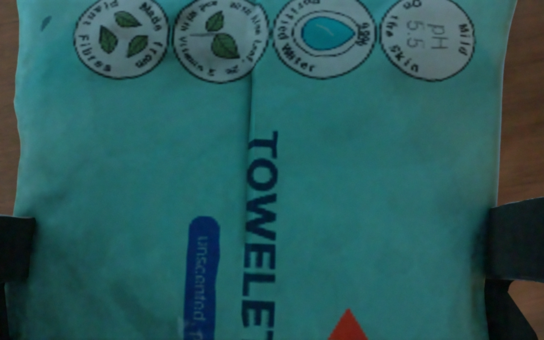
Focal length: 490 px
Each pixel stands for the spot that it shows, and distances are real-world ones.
As the crow flies, the spot at pixel (277, 144) to the spot at pixel (258, 289) is 2.0 cm.
As the crow flies, the spot at pixel (60, 58) to the spot at pixel (496, 189) is 6.9 cm.
As the crow flies, the spot at pixel (369, 105) to the spot at pixel (129, 38) is 3.8 cm.
The spot at pixel (129, 38) sits 7.4 cm from the camera.
From the lens, the spot at pixel (277, 144) is about 7.0 cm away.
